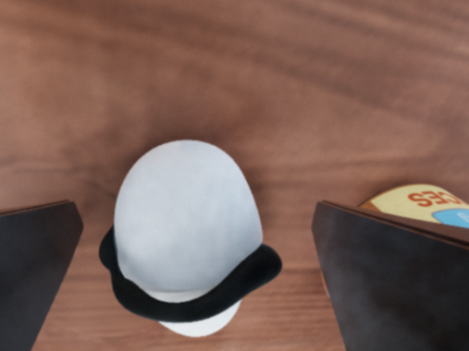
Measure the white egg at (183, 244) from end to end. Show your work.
True size ≈ 5.0 cm
Edge pixels: (144, 155), (220, 328)
Size in pixels = √((220 - 144)² + (328 - 155)²) = 189 px
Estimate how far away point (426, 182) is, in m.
0.135
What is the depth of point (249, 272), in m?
0.075
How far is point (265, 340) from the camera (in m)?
0.150
